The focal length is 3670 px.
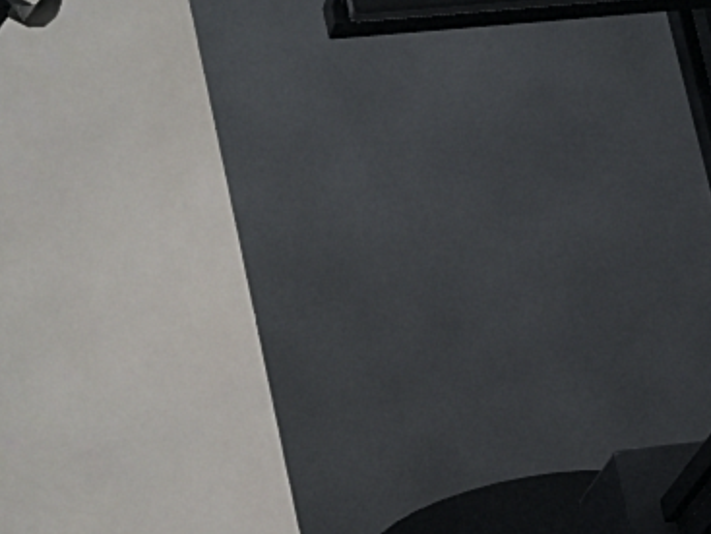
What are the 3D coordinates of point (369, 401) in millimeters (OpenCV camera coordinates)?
(7, 66, 1787)

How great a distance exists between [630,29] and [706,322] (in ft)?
0.544

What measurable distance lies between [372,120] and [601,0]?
2.815 feet

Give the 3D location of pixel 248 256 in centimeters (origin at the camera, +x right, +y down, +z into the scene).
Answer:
(-5.2, -0.5, 180.6)

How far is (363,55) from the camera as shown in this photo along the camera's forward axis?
1865 mm

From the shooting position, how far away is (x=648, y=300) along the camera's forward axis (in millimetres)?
1839

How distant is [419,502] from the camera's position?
177.0 centimetres

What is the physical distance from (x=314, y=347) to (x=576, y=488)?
0.206 m

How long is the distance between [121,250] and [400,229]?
0.869 metres

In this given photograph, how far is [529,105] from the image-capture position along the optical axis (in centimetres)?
187.2

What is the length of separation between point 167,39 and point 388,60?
0.878m

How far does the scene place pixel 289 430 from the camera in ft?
5.815

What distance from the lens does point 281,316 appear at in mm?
1796

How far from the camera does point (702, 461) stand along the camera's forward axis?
1.463 metres

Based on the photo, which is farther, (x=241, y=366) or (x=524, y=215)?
(x=524, y=215)

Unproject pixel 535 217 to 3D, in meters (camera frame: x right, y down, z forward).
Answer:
(0.090, -0.025, 1.846)

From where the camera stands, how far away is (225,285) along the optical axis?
96.6 centimetres

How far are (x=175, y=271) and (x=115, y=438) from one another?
0.165 ft

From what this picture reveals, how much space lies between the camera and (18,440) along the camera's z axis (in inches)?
36.87
